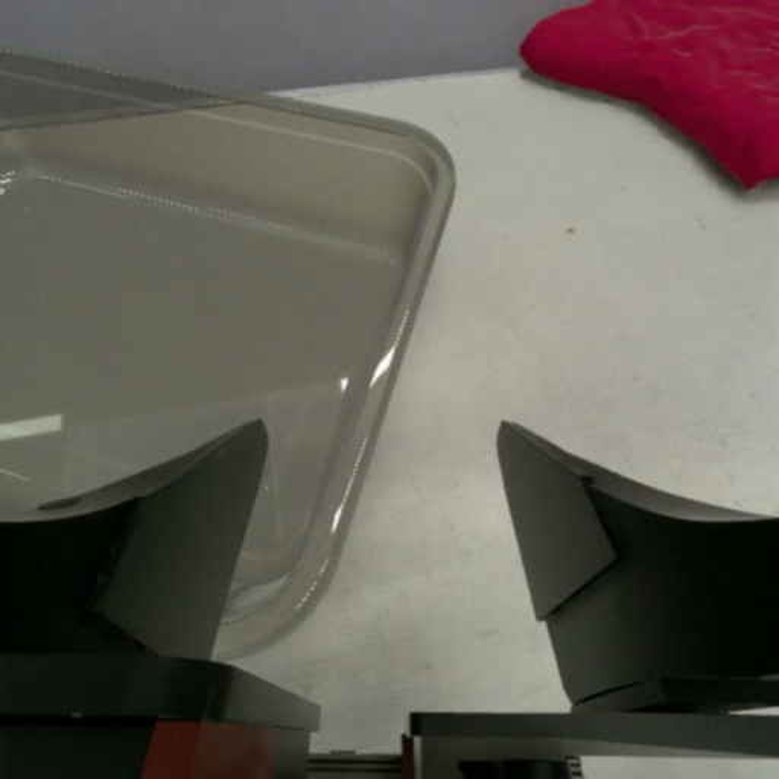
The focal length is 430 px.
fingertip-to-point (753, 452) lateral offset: Right 0.244 metres
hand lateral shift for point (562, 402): Right 0.122 metres
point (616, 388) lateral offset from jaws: Right 0.163 metres
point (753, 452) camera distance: 0.283 metres
